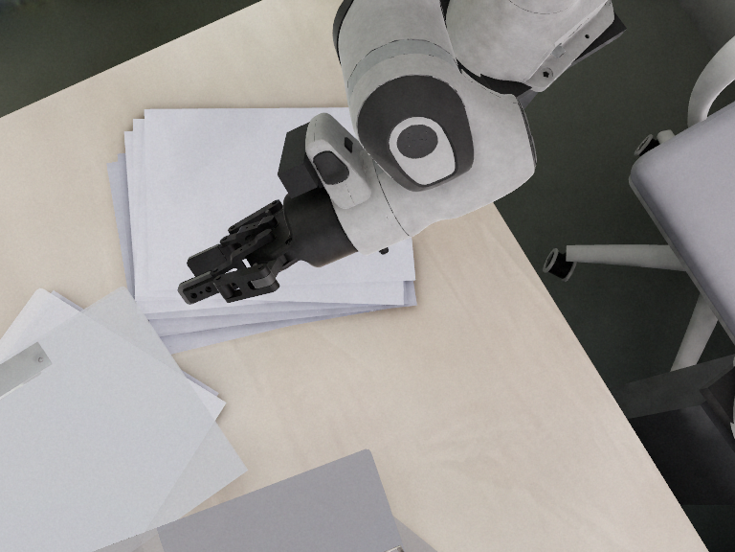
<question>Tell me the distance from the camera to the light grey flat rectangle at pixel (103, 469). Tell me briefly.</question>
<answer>Roughly 37.1 inches.</answer>
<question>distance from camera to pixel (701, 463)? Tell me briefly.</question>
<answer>46.8 inches.</answer>
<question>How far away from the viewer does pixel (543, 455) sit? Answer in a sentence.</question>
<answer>It's about 41.9 inches away.</answer>
